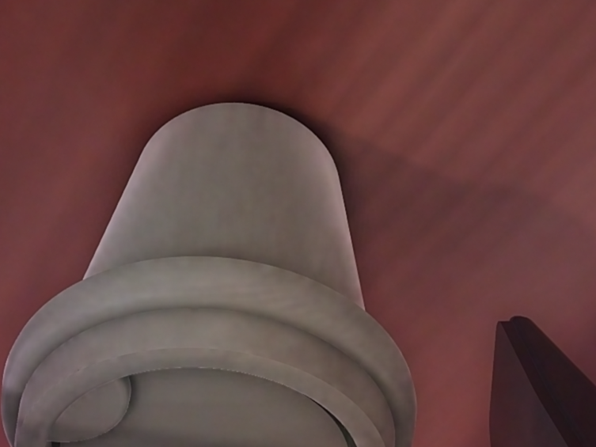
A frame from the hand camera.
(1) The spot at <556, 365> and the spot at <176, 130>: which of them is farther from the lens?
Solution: The spot at <176, 130>
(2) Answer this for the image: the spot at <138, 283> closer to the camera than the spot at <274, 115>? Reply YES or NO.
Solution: YES
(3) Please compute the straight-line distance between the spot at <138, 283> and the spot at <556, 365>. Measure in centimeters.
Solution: 3.3 centimeters
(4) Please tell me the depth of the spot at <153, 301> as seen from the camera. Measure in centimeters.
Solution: 6.4 centimeters
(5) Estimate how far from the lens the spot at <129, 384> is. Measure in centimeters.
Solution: 6.5 centimeters
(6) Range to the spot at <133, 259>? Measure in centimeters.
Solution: 7.2 centimeters
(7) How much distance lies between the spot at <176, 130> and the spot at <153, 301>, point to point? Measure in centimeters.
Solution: 3.3 centimeters
